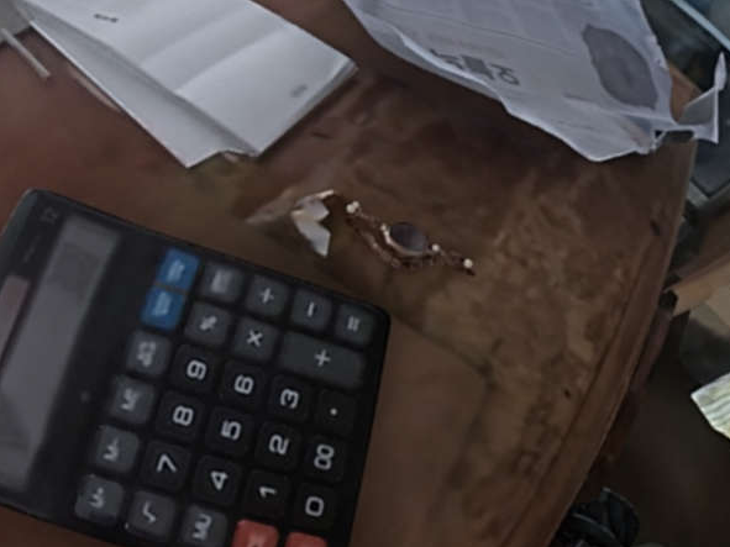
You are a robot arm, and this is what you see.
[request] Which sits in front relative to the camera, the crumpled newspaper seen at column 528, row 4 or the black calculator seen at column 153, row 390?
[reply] the black calculator
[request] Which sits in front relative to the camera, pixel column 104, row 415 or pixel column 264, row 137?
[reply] pixel column 104, row 415
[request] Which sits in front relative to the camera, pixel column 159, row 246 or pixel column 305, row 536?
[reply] pixel column 305, row 536
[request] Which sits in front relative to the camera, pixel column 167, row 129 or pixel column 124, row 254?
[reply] pixel column 124, row 254
